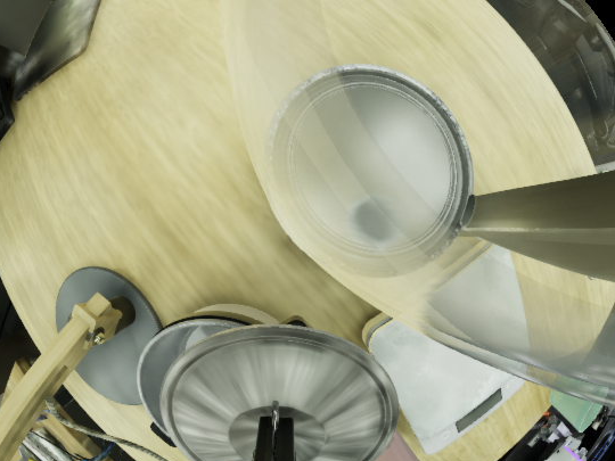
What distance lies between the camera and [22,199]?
7.03 inches

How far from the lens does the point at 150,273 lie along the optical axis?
0.631 feet

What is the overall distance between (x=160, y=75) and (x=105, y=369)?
0.29 meters

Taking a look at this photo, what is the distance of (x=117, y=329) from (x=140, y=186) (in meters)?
0.12

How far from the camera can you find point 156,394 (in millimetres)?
150

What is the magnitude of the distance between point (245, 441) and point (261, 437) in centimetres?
3.0

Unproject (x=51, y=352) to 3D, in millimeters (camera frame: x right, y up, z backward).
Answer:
(-157, -74, -96)

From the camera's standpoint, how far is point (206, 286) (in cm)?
19.6

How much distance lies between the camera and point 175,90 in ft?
0.63

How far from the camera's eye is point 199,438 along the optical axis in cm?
9.5

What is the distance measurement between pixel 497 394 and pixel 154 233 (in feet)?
1.23

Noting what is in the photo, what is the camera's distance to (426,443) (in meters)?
0.19

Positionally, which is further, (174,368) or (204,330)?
(204,330)

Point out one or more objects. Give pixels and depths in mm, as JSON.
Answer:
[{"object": "desk lamp", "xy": [111, 313], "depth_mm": 149}]

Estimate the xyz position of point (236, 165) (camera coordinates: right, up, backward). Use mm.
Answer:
(-54, 51, -196)

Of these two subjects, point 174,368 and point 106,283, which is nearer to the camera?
point 174,368

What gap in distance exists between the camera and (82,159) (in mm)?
186

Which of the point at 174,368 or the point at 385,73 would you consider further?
the point at 385,73
